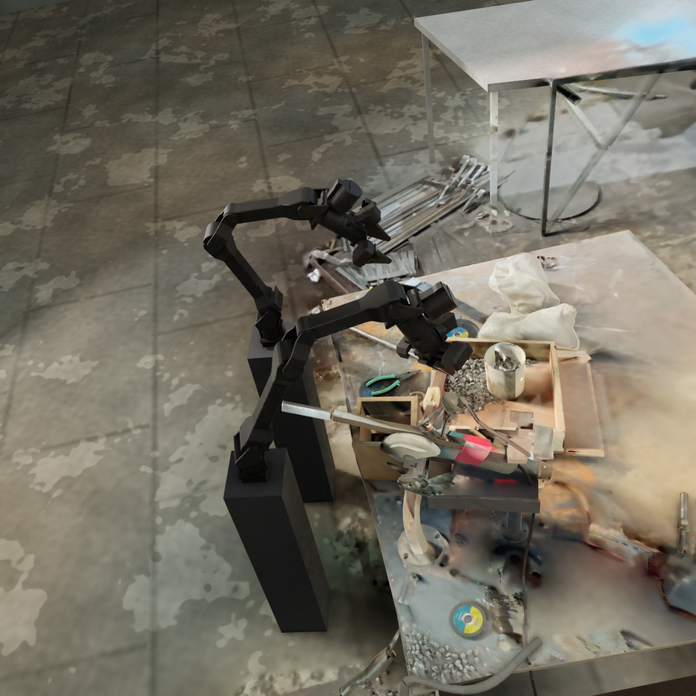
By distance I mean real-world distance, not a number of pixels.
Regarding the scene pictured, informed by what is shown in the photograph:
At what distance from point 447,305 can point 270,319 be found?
2.184ft

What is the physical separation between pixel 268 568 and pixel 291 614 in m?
0.27

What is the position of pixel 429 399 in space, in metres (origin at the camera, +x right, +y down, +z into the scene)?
(0.181, 0.114, 1.680)

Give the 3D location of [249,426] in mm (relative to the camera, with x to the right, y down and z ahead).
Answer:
(-223, 177, 1705)

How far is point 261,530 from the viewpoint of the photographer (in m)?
1.88

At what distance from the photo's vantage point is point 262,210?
181.6cm

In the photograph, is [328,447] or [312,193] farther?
[328,447]

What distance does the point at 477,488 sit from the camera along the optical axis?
1.50m

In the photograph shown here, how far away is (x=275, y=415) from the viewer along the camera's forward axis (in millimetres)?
2281

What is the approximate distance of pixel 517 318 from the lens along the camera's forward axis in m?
1.97

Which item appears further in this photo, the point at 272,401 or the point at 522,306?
the point at 522,306

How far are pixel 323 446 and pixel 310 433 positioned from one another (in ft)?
0.44

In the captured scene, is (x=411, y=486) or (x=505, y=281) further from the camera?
(x=505, y=281)

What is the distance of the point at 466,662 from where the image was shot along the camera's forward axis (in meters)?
1.43

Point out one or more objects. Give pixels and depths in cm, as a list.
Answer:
- grey curved tube (506,670): 140.3 cm
- cutting disc (478,628): 148.0 cm

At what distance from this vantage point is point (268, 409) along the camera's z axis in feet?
5.42

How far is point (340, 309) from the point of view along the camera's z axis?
59.85 inches

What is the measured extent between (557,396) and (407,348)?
0.39 meters
